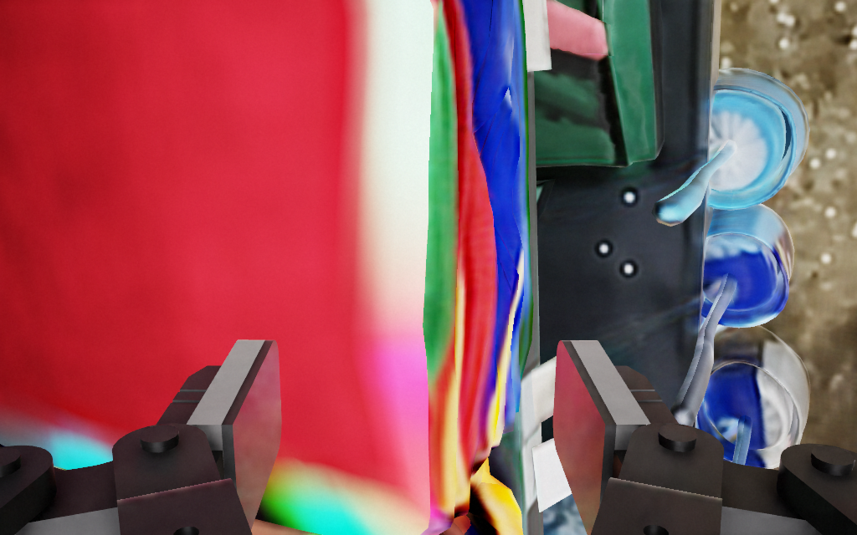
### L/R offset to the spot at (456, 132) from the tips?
0.012 meters to the right

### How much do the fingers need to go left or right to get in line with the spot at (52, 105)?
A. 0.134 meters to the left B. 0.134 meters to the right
A

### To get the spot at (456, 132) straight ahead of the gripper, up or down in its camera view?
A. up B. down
A

